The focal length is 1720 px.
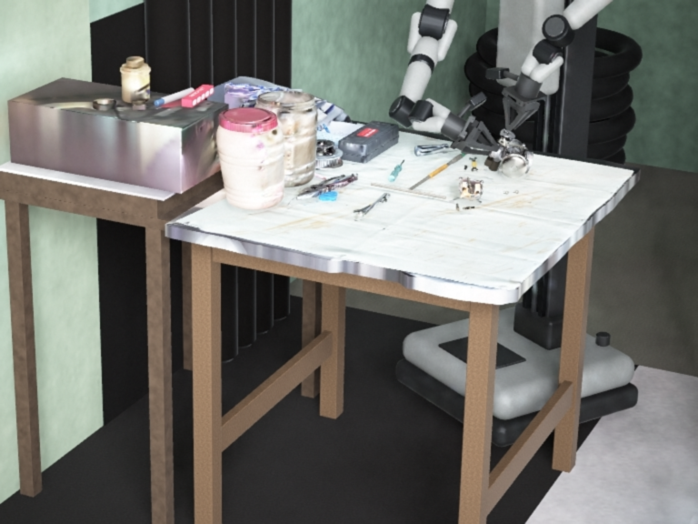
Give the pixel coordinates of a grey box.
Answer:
[172, 152]

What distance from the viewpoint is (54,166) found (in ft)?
12.975

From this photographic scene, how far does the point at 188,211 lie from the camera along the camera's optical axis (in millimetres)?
3876

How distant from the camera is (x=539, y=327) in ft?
15.373

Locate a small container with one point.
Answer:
(136,84)

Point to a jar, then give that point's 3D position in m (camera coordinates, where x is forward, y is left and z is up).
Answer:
(247, 153), at (3.816, 0.225, 0.241)

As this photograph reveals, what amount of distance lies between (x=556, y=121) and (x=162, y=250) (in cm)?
118.0

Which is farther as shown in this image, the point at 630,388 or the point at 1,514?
the point at 630,388

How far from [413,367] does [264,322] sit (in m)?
0.636

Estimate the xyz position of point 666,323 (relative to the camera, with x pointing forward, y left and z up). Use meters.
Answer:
(5.381, -0.994, -0.192)

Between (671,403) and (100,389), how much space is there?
62.84 inches

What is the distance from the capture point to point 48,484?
171.01 inches

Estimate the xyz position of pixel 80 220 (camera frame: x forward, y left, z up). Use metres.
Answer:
(4.360, 0.681, 0.105)

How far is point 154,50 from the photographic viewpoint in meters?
4.437

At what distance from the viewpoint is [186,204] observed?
12.891 ft

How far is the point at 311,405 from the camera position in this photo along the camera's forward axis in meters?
4.792

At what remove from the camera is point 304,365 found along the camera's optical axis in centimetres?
448.5

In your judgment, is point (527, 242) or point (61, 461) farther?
point (61, 461)

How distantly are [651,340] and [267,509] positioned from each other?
1.553 metres

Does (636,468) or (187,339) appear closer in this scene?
(636,468)
